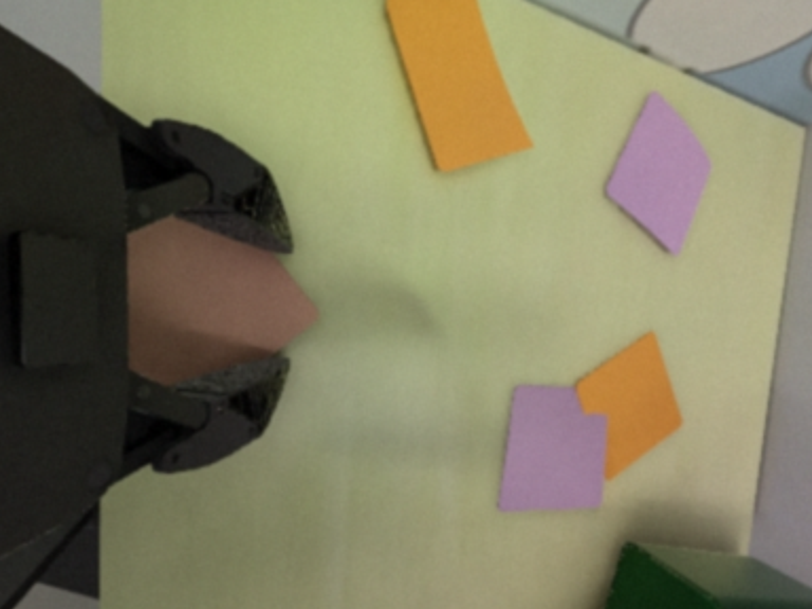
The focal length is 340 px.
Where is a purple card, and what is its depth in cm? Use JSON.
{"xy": [569, 457], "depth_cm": 27.3}
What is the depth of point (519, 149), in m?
0.238
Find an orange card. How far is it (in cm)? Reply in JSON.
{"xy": [457, 77], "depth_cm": 21.6}
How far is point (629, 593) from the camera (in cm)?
29.1
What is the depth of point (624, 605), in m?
0.291
